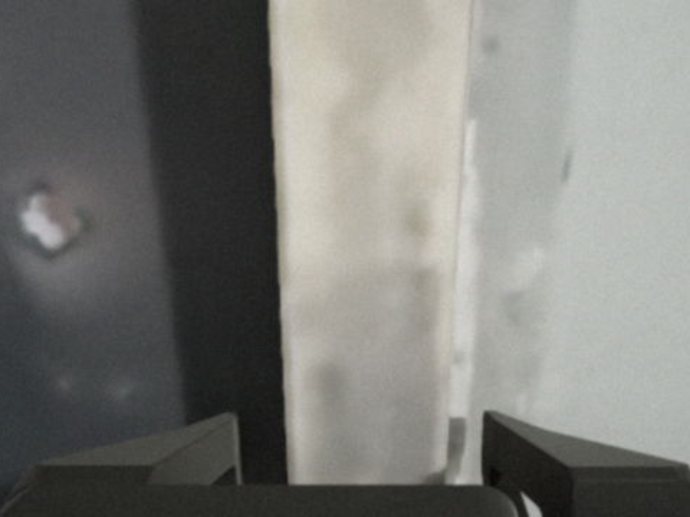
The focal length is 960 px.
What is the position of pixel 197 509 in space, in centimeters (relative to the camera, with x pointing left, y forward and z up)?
(2.0, 13.0, -3.4)

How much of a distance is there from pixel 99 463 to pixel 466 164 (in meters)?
0.09

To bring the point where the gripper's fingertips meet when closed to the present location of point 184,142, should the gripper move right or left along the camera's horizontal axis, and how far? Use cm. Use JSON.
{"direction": "left", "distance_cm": 3.9}

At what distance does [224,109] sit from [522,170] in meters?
0.07

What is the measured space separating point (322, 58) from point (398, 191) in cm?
2.5

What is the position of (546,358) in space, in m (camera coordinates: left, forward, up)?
(-0.045, 0.215, -0.022)

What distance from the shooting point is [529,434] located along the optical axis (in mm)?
170

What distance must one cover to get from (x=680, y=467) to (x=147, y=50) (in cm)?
13.5

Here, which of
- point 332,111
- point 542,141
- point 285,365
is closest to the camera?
point 332,111

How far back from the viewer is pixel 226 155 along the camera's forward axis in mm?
216

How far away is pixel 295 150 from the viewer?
15.3 cm

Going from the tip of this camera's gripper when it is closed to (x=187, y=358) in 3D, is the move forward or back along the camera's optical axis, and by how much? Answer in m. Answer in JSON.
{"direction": "forward", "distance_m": 0.020}

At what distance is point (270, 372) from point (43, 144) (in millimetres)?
75

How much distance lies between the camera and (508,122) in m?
0.19

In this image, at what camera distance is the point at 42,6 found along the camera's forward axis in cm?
20.0

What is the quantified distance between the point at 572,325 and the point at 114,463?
0.362ft

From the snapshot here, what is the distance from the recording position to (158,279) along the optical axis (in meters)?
0.23

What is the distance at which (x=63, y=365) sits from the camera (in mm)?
232

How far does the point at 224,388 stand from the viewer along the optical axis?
0.779 ft

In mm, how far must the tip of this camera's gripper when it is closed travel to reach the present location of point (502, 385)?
34

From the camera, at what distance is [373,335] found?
167 mm

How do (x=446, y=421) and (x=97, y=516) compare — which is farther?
(x=446, y=421)

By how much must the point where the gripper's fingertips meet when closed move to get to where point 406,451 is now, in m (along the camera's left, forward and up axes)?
(-0.007, -0.036, 0.004)

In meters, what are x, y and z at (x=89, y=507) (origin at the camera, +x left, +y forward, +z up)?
(0.034, 0.131, -0.033)

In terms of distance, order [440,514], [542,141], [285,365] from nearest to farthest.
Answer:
[440,514] → [285,365] → [542,141]

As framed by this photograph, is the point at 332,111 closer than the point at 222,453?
Yes
